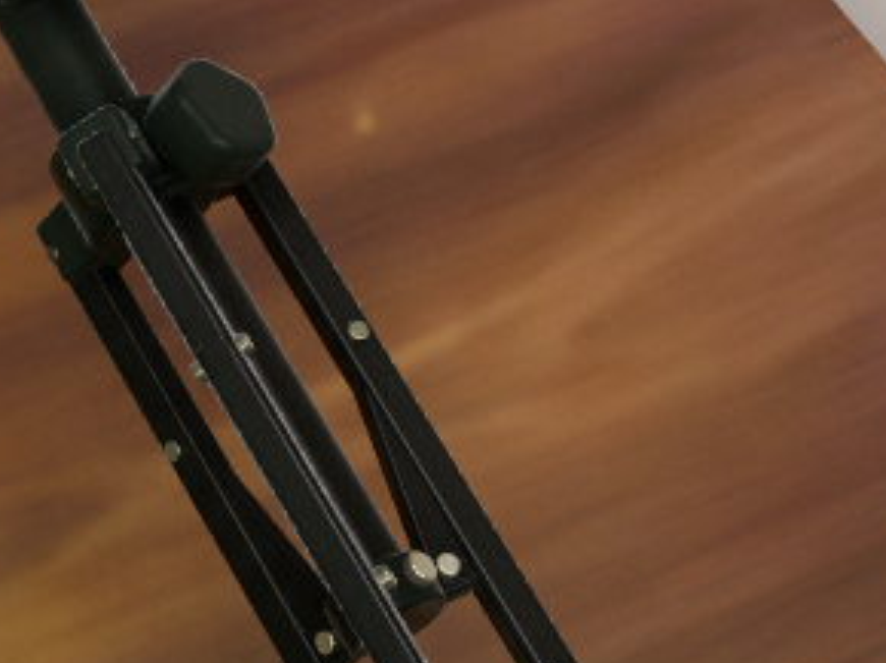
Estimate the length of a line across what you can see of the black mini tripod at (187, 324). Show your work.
Actual size ~ 4.1 cm
Edge pixels: (113, 366), (323, 249)
Apparent size = sqrt((323 - 113)**2 + (366 - 249)**2) = 240 px
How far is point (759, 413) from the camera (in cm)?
68.9
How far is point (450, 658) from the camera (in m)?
0.654
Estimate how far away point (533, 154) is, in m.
0.724
